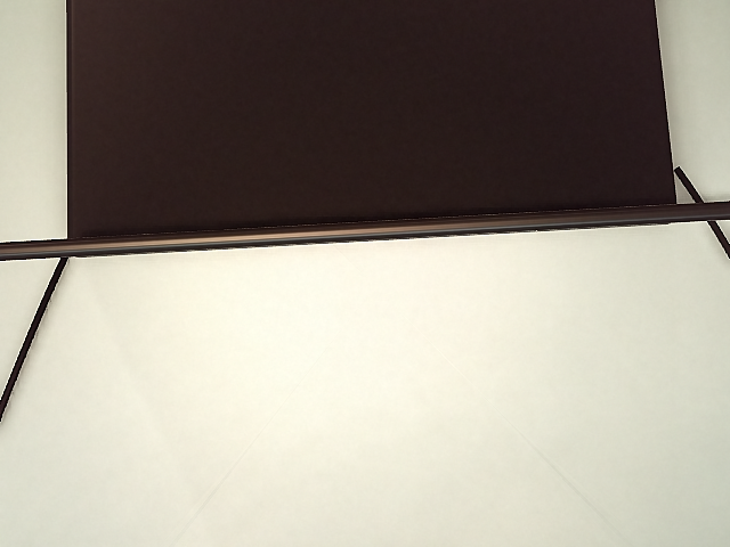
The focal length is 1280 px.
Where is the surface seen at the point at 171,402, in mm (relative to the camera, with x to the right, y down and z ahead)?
(-119, 80, 790)

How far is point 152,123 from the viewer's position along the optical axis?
2.650ft

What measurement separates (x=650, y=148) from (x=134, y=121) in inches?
12.78

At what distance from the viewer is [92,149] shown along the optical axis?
80.5 cm

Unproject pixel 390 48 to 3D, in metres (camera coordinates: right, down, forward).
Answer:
(0.016, -0.143, 0.816)

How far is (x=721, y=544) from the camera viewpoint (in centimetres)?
76.6

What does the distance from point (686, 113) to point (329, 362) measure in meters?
0.280

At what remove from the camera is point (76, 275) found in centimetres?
80.9

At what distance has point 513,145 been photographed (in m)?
0.800

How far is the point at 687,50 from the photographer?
833 mm

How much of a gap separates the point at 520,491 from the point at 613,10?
310 mm

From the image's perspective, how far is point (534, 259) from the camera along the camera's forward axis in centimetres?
80.5

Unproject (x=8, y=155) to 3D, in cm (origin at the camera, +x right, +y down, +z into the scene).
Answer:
(-23.0, -7.6, 82.7)

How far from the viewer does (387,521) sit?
30.41 inches

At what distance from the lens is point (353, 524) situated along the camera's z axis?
0.772 meters

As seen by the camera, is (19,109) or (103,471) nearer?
(103,471)

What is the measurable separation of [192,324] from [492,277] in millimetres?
190

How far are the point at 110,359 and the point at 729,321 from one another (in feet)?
1.265

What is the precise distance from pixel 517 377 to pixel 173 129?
265 mm
